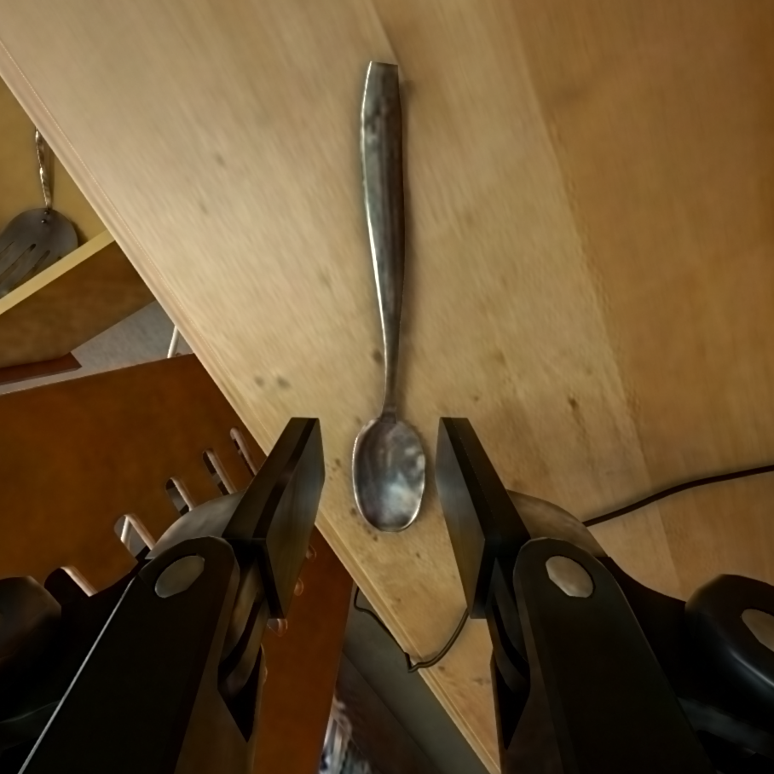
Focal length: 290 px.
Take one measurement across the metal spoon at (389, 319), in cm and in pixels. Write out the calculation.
Real size: about 21.0 cm
Edge pixels: (389, 63), (389, 533)
Size in the image = 533 - 63 = 470 px
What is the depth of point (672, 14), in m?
0.110
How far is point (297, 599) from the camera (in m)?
0.328
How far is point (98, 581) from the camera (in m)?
0.185
